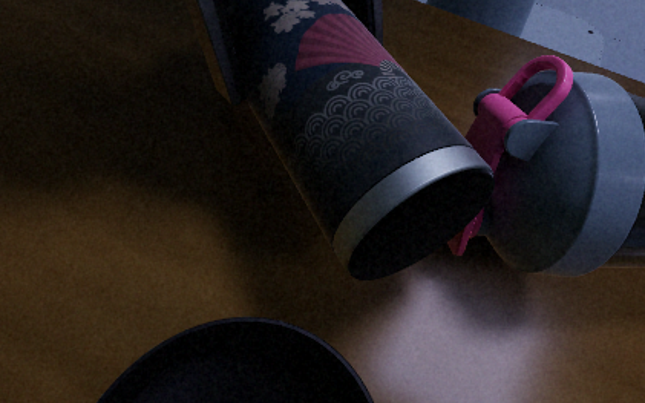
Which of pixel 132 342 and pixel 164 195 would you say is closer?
pixel 132 342

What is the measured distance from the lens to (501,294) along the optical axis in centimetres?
20.2

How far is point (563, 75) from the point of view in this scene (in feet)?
0.487

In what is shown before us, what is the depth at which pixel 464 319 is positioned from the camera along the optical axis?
0.640ft

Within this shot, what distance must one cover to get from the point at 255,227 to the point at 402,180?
11.4 centimetres

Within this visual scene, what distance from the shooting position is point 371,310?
197mm

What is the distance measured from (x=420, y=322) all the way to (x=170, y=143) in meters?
0.172

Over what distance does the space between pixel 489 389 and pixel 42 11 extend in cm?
38.1

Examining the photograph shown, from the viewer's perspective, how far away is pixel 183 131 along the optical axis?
0.257 metres

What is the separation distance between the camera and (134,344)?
0.187m

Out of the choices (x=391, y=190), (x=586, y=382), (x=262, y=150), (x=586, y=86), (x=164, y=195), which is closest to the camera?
(x=391, y=190)

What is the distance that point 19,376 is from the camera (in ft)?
0.587

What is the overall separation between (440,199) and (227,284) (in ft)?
0.379

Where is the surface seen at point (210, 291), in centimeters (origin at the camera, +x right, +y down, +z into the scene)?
(-5.1, 4.2, 20.0)

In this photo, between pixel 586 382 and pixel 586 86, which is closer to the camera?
pixel 586 86

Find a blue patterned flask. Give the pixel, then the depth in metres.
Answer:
(399, 198), 0.124 metres

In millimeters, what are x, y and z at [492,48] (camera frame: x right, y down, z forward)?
(139, -124, 322)

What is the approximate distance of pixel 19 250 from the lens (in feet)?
0.690
